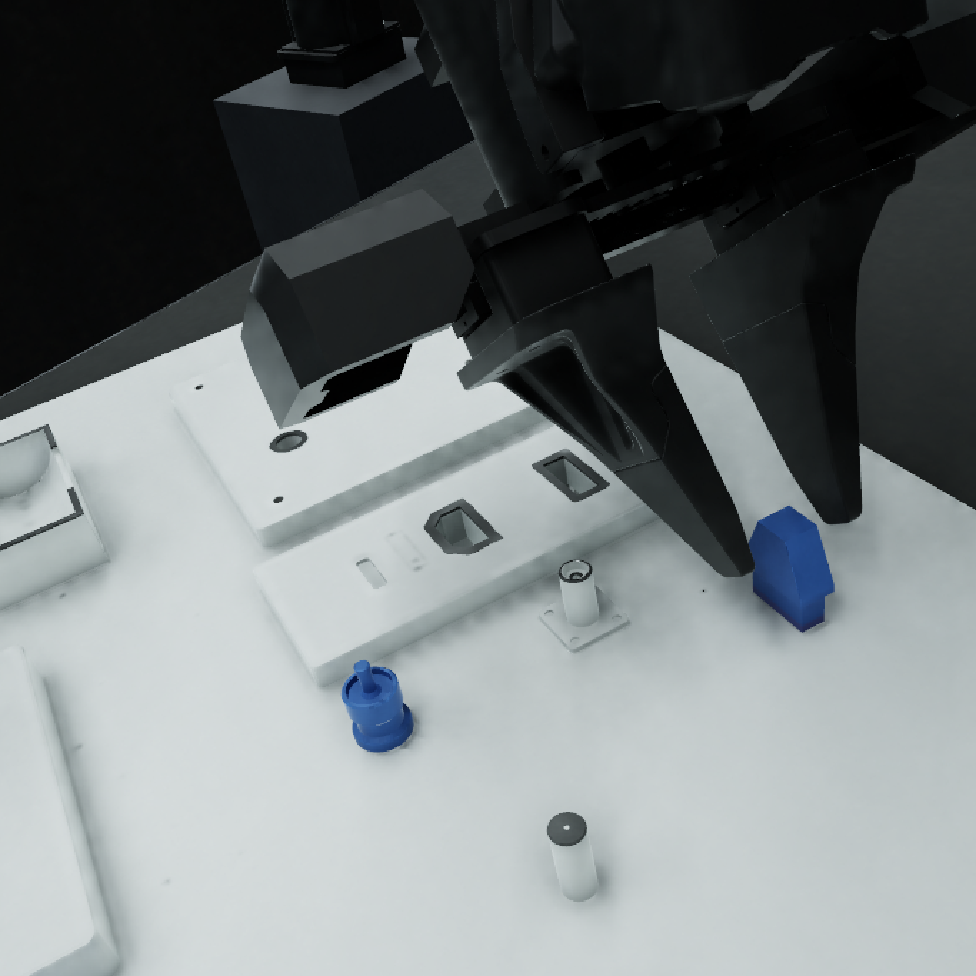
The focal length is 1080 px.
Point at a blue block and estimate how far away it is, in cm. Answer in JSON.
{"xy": [785, 588], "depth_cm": 25.2}
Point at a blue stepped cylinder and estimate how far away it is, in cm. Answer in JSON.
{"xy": [363, 699], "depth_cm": 25.0}
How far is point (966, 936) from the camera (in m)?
0.193
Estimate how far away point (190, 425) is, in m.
0.377
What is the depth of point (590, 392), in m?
0.248
